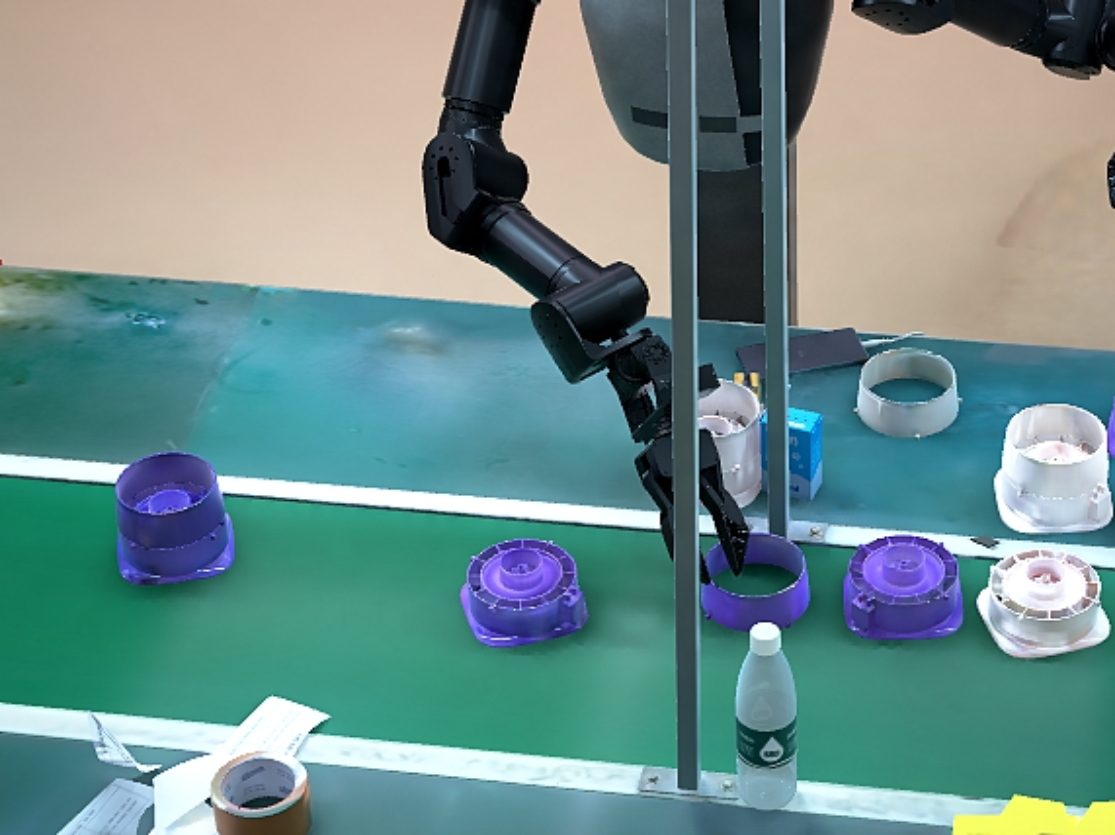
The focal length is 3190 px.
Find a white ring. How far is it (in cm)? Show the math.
Location: (942, 412)
Endpoints: (859, 383), (960, 403)
Size in pixels = √((960 − 859)² + (403 − 383)²) = 103 px
True size ≈ 13.0 cm
Depth = focal length × true size / size in pixels = 3190 × 13.0 / 103 = 402.6 cm
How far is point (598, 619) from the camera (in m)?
3.673
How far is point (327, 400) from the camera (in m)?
4.010
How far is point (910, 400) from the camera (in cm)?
399.0
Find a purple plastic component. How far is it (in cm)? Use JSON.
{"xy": [772, 551], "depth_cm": 373.1}
